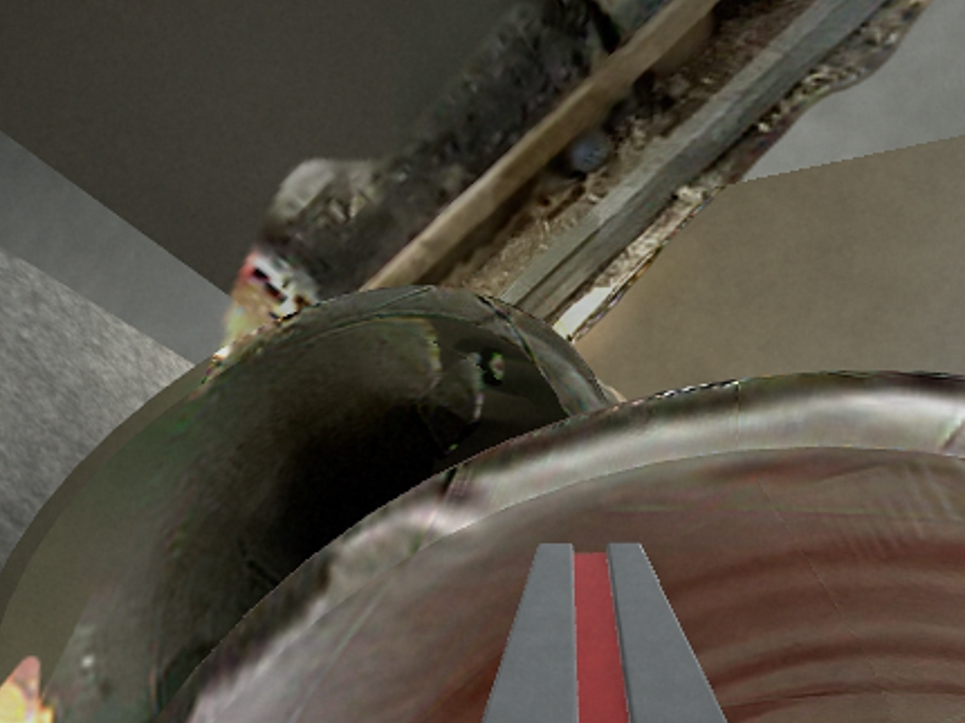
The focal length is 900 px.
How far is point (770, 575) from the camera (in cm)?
16.2
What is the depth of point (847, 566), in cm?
15.6
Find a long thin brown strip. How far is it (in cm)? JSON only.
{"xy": [685, 19], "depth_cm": 146.3}
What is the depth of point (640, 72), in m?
1.456
